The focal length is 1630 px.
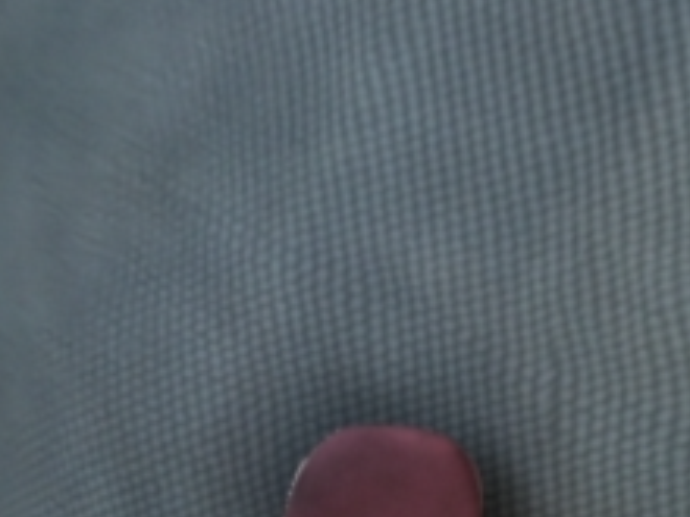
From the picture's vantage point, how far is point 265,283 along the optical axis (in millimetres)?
177

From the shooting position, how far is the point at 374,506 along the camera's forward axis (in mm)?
165

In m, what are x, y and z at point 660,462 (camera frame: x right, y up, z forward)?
(0.032, -0.021, 0.170)

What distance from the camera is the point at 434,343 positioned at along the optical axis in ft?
0.565

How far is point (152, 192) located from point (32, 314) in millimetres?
20

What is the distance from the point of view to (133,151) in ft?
0.604

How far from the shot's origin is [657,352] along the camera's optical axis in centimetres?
16.6

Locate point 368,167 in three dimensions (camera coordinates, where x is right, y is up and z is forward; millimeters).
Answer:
(2, 10, 170)

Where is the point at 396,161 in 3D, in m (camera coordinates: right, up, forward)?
(0.005, 0.010, 0.169)

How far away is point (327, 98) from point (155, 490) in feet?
0.157

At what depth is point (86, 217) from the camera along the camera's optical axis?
0.186 metres

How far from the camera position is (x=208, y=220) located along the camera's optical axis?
0.591ft

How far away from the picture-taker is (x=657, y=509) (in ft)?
0.562

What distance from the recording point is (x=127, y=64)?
18.2 centimetres
